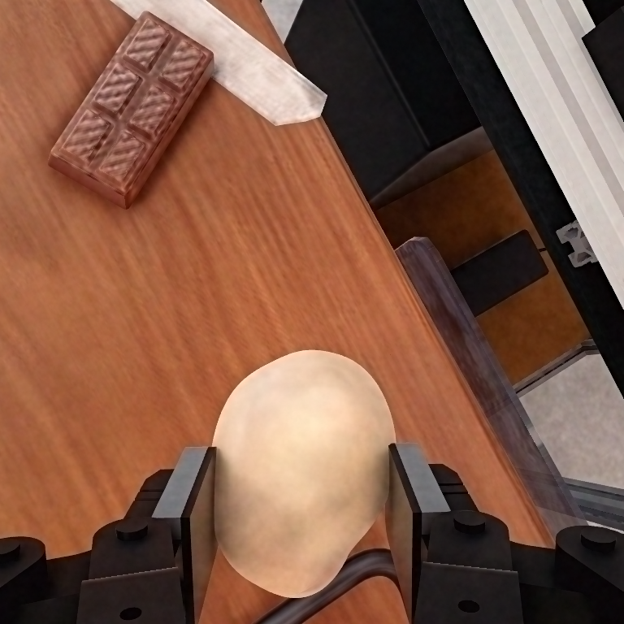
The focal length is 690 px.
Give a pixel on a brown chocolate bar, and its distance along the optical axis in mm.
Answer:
[114, 118], 238 mm

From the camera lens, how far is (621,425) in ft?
3.435

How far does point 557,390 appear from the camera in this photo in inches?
40.42

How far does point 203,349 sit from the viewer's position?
0.248 m

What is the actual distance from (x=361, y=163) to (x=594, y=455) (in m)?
0.670

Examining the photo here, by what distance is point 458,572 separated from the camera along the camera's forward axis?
88 millimetres

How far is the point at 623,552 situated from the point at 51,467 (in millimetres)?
186

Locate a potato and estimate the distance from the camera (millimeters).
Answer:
(309, 424), 146 millimeters

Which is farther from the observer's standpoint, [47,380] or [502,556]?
[47,380]

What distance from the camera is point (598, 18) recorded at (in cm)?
34.0

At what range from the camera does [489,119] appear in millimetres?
320

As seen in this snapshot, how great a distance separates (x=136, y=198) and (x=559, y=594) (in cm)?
19.5

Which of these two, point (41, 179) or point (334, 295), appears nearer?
point (41, 179)

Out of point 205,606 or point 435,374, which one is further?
point 435,374

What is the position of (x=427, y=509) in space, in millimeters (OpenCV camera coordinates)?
(20, 34, 119)

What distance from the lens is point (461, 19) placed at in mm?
320

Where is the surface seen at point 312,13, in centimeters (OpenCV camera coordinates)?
(0.0, -23.3, 54.1)

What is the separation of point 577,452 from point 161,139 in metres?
0.938

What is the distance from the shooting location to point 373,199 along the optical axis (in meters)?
0.626
